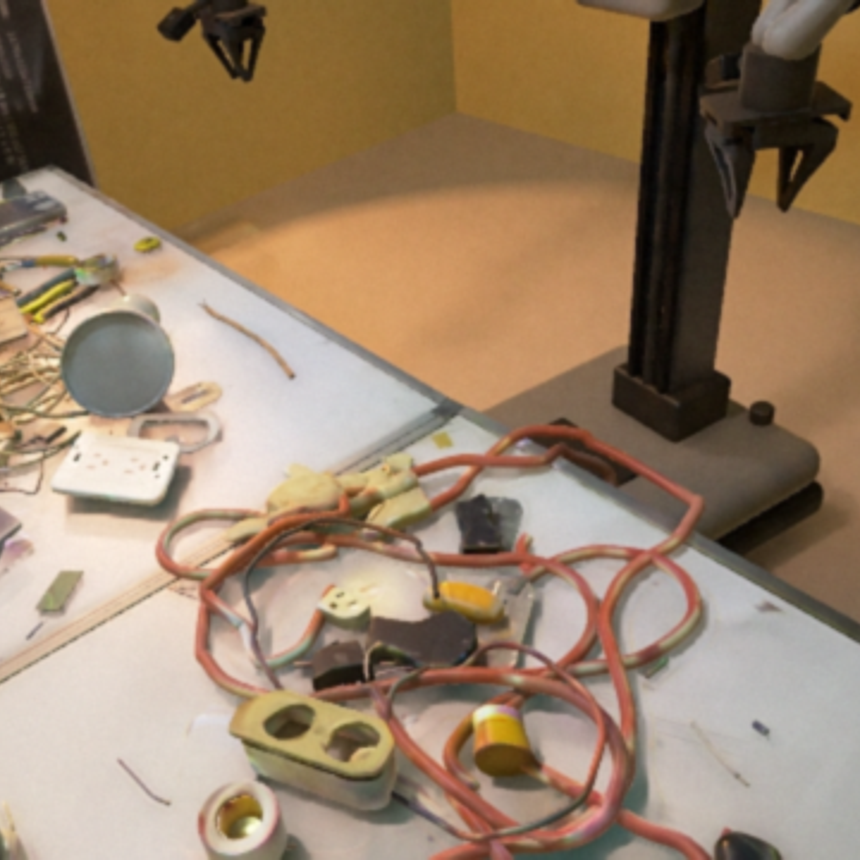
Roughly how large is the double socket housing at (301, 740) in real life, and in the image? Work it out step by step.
Actual span ≈ 10.8 cm
Edge pixels: (232, 717), (396, 772)
Span in pixels = √((396 − 232)² + (772 − 717)²) = 173 px
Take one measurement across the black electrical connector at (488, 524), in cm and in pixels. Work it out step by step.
Actual span ≈ 5.1 cm
Edge pixels: (456, 524), (520, 524)
Span in pixels = 520 − 456 = 64 px
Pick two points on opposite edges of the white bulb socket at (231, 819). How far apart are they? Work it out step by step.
Actual span ≈ 5.0 cm
Edge pixels: (198, 819), (284, 819)
Span in pixels = 284 − 198 = 86 px
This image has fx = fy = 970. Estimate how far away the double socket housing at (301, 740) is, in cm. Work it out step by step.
Depth = focal length × actual span / span in pixels = 970 × 10.8 / 173 = 60.6 cm
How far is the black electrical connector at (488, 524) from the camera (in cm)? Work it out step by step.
Depth = focal length × actual span / span in pixels = 970 × 5.1 / 64 = 77.3 cm
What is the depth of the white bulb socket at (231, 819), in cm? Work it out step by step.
Depth = focal length × actual span / span in pixels = 970 × 5.0 / 86 = 56.4 cm
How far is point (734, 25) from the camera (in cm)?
130.1
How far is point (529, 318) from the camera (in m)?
2.42
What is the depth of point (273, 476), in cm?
87.2
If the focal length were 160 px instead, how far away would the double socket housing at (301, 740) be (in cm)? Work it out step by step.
Depth = focal length × actual span / span in pixels = 160 × 10.8 / 173 = 10.0 cm
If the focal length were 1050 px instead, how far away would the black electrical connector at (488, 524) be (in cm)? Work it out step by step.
Depth = focal length × actual span / span in pixels = 1050 × 5.1 / 64 = 83.7 cm
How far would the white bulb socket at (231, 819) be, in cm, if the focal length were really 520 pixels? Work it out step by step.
Depth = focal length × actual span / span in pixels = 520 × 5.0 / 86 = 30.2 cm
